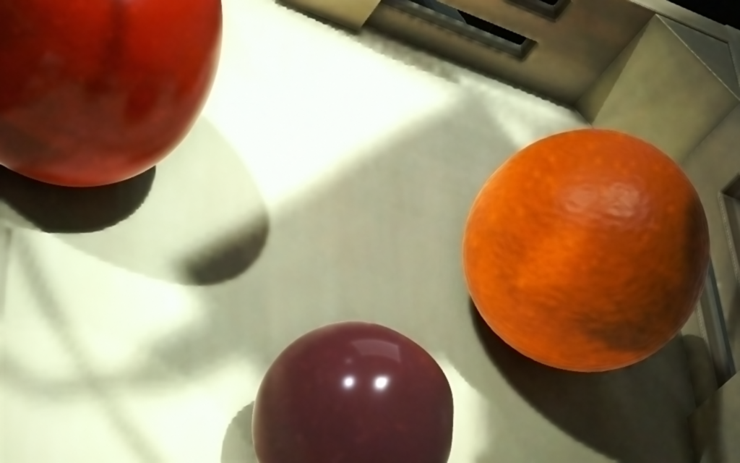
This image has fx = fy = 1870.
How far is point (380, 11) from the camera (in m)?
0.612
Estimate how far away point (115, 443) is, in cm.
45.8
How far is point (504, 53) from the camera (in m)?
0.629
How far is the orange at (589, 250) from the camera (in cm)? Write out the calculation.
Physical span ~ 7.0 cm
Edges: (462, 250), (710, 250)
Span in pixels = 710 - 462 = 248 px
Distance = focal length * physical span / span in pixels = 1870 * 7.0 / 248 = 52.8 cm
